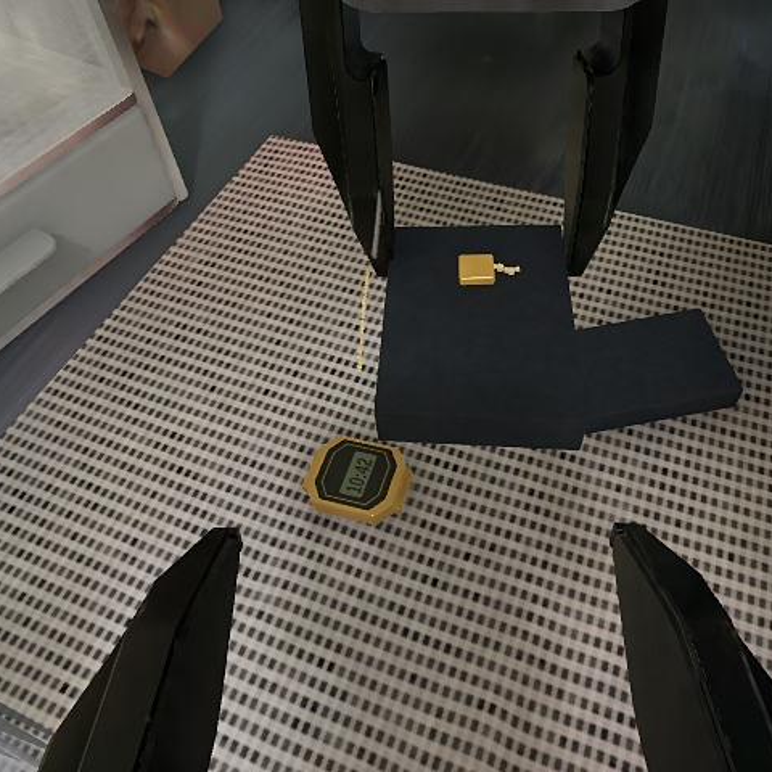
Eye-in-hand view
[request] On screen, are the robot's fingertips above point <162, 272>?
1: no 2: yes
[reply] 1
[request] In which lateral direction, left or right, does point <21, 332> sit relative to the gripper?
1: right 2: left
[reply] 2
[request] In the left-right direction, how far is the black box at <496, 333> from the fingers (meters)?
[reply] 0.015 m to the right
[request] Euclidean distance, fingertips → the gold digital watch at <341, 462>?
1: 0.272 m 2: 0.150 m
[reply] 2
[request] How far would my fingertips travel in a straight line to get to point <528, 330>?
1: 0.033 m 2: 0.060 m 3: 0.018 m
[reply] 2
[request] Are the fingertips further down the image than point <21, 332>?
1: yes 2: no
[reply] 1
